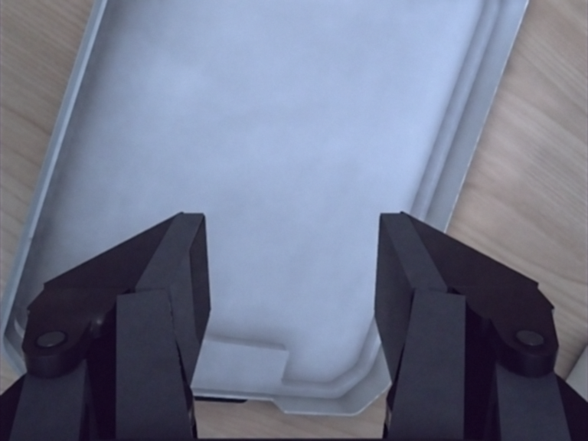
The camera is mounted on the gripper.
The point at (308, 109) sits 123mm from the gripper's fingertips.
In the photo, the point at (202, 25) is found to the left of the gripper.
For the fingers to point right at the point at (202, 25), the wrist-cam view says move up.
In the gripper's frame, the point at (148, 72) sits relative to its pointing line, up or down, at 36mm up.
